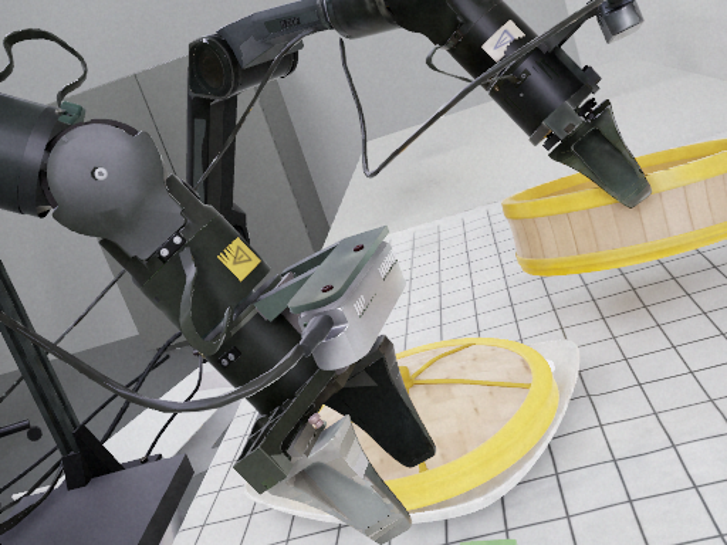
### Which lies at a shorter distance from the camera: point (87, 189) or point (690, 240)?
Point (87, 189) is nearer.

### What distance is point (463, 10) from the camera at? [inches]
Around 23.9 inches.

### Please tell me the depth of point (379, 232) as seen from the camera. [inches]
Roughly 15.8 inches.

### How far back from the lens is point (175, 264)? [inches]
Its depth is about 15.6 inches.

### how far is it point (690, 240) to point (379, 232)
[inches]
It's about 13.0 inches.

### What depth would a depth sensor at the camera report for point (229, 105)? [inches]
I'd say 34.9 inches.

